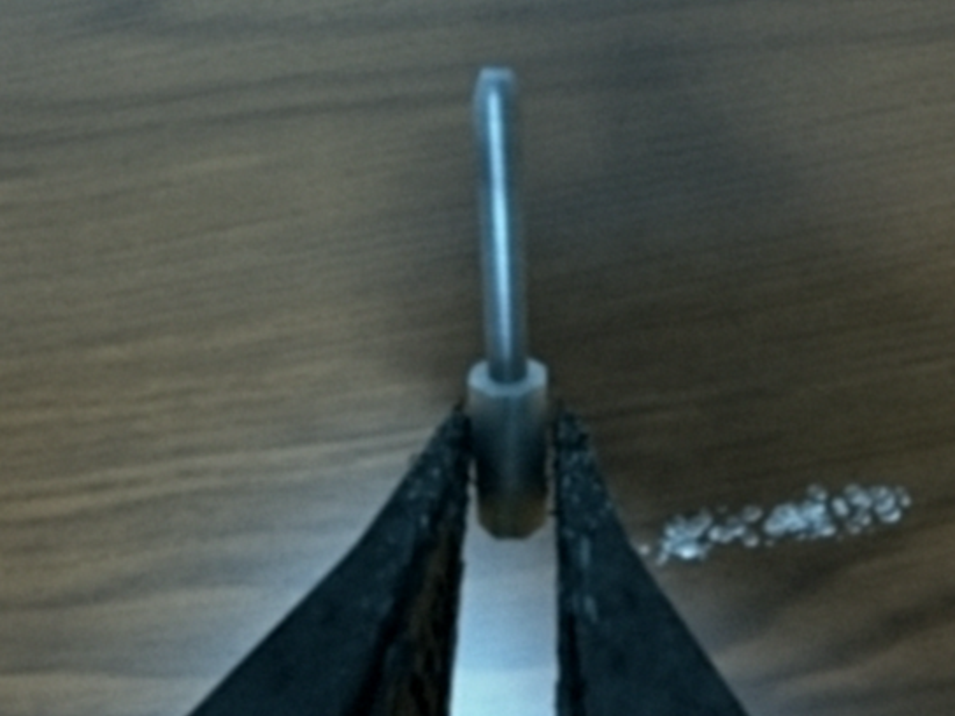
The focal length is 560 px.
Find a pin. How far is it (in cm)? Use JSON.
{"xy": [508, 392], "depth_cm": 9.2}
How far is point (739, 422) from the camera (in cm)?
17.2
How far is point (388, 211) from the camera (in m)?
0.19
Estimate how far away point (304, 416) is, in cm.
17.7
